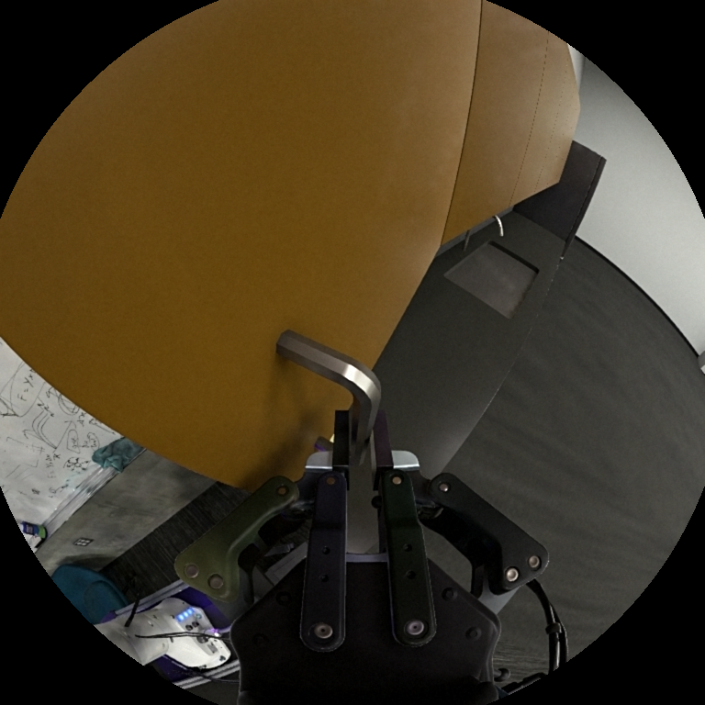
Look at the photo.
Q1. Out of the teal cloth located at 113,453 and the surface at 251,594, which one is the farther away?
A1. teal cloth located at 113,453

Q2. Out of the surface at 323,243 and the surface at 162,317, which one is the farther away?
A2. surface at 323,243

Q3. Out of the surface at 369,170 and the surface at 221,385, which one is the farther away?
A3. surface at 369,170

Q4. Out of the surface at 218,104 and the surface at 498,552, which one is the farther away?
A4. surface at 498,552

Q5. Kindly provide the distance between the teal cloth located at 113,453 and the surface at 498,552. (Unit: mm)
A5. 1039

